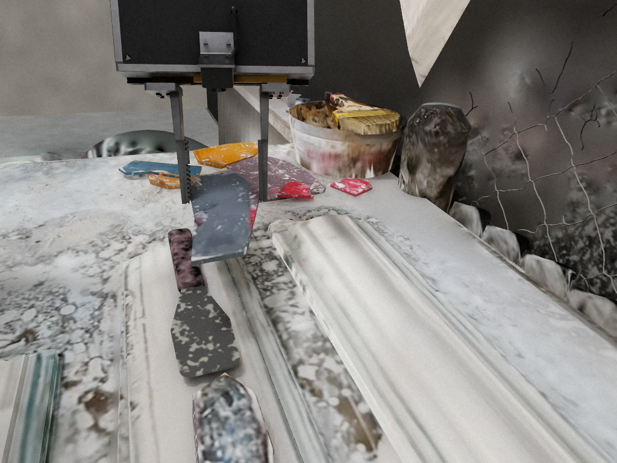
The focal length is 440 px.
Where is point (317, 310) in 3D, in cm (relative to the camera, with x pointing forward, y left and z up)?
(40.4, -0.9, -7.3)

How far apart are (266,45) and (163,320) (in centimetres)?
24.4

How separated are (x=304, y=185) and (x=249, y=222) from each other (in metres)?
0.292

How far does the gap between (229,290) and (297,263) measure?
85 millimetres

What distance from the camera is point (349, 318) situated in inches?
15.24

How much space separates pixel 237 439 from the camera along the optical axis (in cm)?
24.7

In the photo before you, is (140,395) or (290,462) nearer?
(290,462)

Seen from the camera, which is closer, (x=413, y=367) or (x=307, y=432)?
(x=307, y=432)

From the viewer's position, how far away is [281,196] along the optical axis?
0.613m

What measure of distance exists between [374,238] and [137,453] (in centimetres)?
32.5

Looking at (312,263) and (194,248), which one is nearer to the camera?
(194,248)

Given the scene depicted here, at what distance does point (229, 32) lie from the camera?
0.357 meters

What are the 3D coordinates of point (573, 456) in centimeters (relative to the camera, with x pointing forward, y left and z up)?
(27.8, -16.7, -14.2)

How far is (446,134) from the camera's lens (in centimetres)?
58.9

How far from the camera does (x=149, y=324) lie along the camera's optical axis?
0.375m

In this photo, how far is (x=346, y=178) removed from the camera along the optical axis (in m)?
0.686

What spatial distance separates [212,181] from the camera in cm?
43.3
